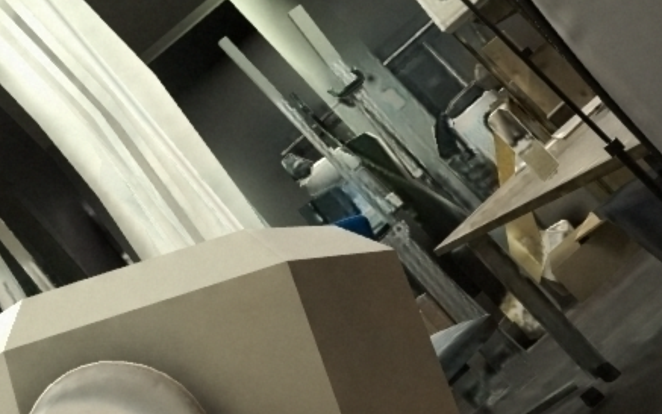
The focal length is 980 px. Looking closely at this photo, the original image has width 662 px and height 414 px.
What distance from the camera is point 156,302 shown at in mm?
156

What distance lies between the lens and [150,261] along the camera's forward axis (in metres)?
0.166

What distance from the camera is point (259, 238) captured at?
16.7 cm

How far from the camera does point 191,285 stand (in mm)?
159

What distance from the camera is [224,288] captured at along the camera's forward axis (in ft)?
0.519

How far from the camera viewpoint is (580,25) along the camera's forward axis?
0.852 m

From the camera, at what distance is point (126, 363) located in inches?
5.77

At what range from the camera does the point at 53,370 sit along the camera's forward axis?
0.152 metres

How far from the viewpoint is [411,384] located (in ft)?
0.567
